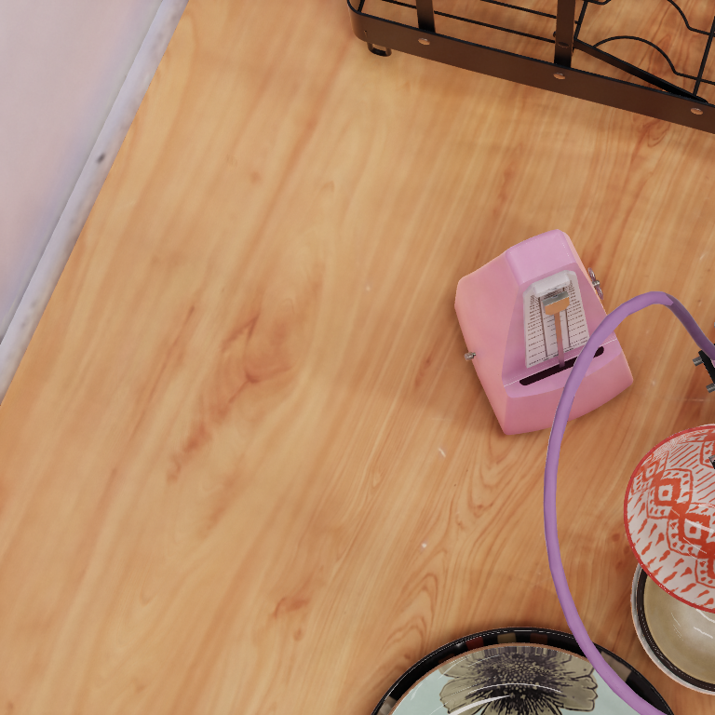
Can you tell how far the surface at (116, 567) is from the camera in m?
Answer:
Maybe 1.53 metres.
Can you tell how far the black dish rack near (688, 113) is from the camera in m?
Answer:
Maybe 1.52 metres.
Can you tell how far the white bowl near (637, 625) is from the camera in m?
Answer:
Maybe 1.43 metres.
